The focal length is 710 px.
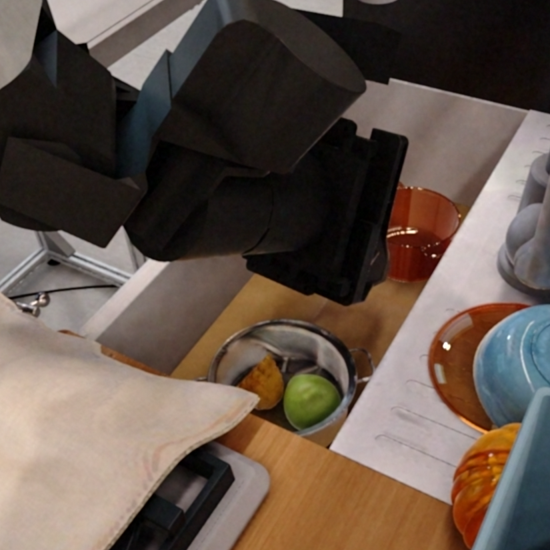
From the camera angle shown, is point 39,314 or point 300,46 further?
point 39,314

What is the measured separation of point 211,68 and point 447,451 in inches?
7.83

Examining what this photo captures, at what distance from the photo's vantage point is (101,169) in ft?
0.931

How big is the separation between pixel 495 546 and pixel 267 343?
32.3 cm

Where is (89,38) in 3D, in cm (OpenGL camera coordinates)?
(-15.4, 19.7, -59.9)

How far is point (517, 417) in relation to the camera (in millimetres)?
313

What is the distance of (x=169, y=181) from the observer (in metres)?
0.308

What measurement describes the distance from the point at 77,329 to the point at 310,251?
31.02 inches

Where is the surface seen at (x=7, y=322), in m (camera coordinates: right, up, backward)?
(-0.139, -0.025, -0.372)

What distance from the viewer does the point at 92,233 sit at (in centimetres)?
29.6

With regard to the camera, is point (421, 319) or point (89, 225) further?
point (421, 319)

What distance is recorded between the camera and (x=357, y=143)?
384 mm

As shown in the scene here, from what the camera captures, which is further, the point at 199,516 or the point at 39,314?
the point at 39,314

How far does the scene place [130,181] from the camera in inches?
11.25

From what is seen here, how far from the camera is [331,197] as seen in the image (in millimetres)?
387

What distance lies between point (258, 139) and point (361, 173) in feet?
0.352

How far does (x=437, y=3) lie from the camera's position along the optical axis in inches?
20.23
